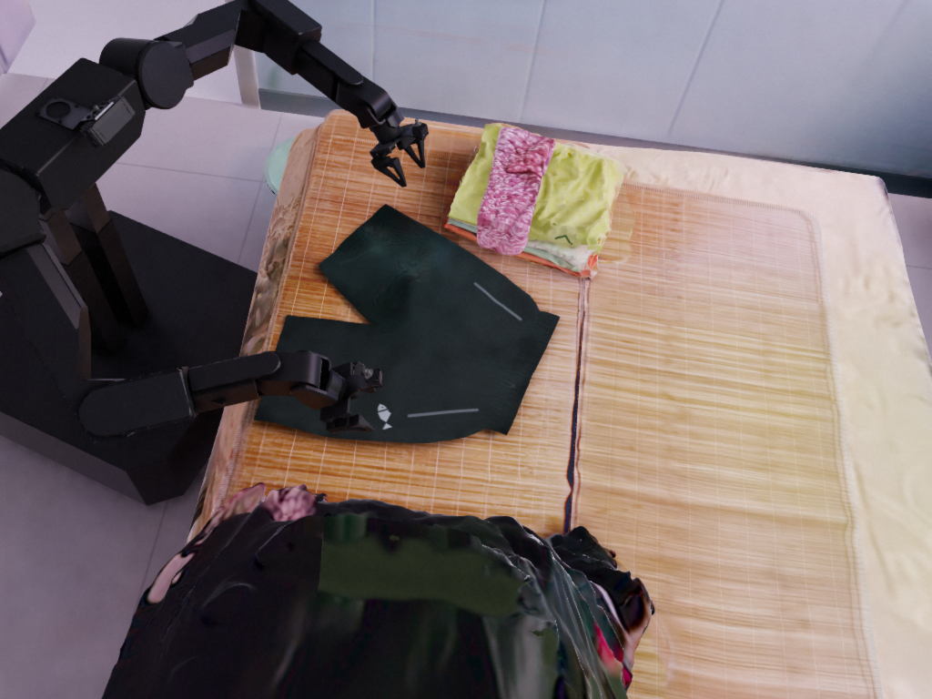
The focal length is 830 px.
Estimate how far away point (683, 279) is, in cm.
196.0
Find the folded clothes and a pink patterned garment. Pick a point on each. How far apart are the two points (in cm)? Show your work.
Folded clothes: at (568, 261), depth ≈ 188.8 cm
Pink patterned garment: at (509, 185), depth ≈ 187.6 cm
Difference across the image ≈ 21.9 cm
Depth difference = 188.8 − 187.6 = 1.2 cm
Total distance = √(difference across the image² + depth difference²) = √(21.9² + 1.2²) = 21.9 cm
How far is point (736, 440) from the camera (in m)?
1.743
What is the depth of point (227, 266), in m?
2.151
